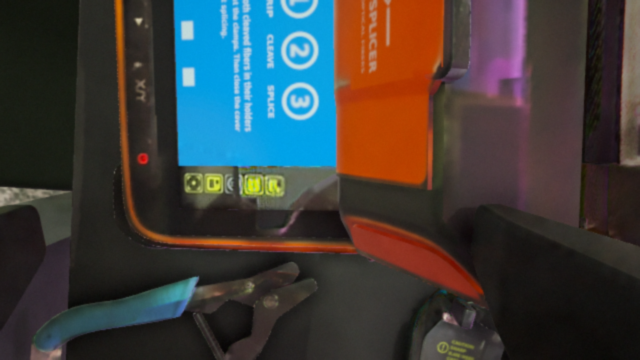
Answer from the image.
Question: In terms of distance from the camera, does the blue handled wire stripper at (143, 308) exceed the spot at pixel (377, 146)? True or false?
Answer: True.

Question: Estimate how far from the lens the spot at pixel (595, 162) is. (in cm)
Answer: 15.3 centimeters.

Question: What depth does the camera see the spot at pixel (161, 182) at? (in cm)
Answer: 17.0 centimeters.

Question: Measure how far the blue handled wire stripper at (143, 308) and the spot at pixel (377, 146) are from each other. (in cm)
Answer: 18.3 centimeters.

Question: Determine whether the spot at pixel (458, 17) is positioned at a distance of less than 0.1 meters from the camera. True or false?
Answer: True.

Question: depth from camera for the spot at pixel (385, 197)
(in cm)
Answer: 10.5 centimeters.

